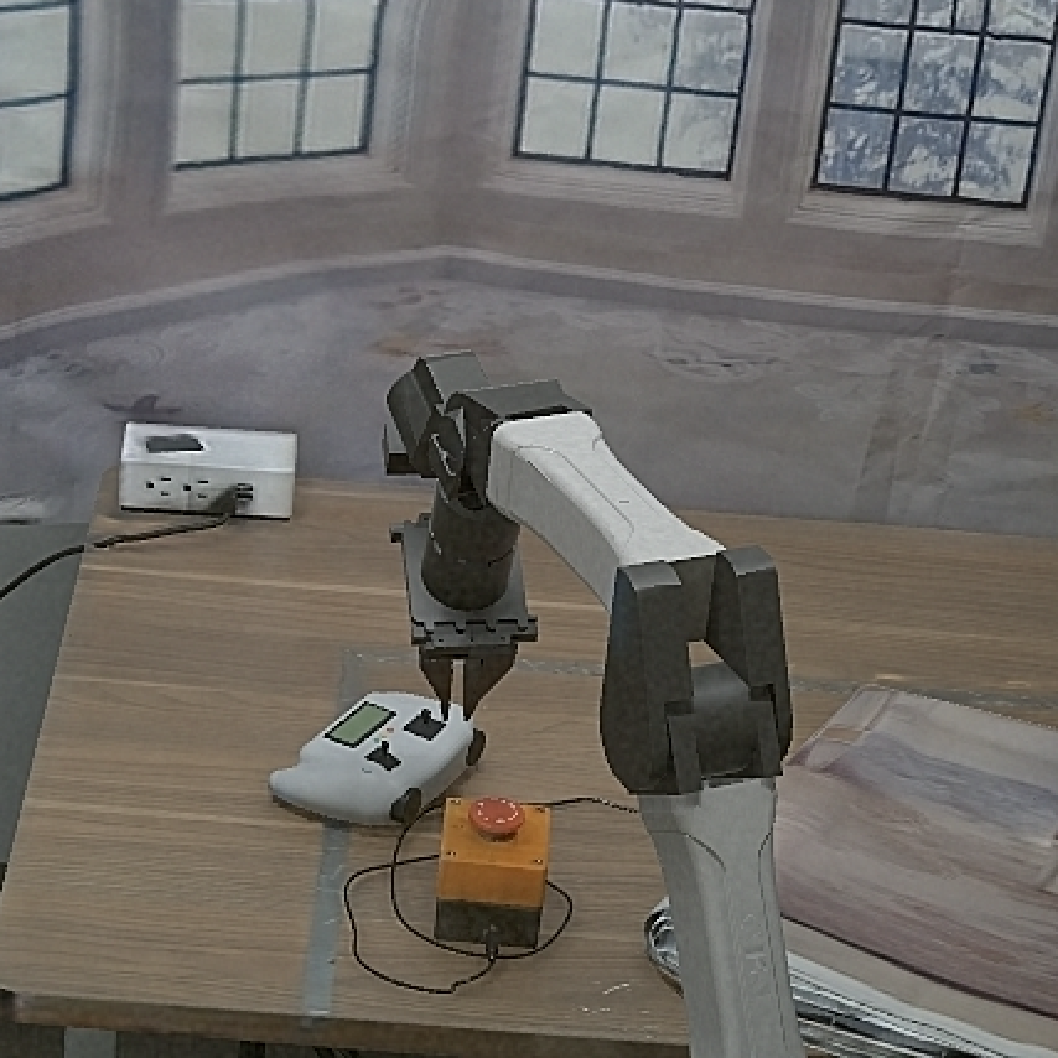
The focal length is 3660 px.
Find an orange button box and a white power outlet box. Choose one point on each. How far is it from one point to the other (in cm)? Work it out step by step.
Orange button box: at (484, 858), depth ≈ 239.6 cm
White power outlet box: at (184, 486), depth ≈ 292.1 cm
Gap across the image ≈ 31.9 cm
Depth gap = 292.1 - 239.6 = 52.5 cm
Total distance = sqrt(gap across the image^2 + depth gap^2) = sqrt(31.9^2 + 52.5^2) = 61.4 cm
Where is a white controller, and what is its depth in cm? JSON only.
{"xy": [415, 747], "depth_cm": 256.3}
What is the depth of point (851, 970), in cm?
236.7
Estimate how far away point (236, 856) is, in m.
2.494
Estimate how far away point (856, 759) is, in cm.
260.4
